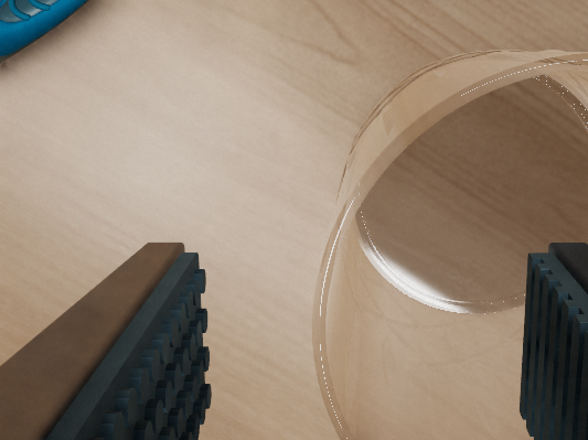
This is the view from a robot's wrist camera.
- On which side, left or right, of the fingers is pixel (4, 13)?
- Left
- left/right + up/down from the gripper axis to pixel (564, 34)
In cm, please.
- Right: 5.1 cm; up: 3.5 cm
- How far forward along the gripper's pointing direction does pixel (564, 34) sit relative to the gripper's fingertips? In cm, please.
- 10.8 cm
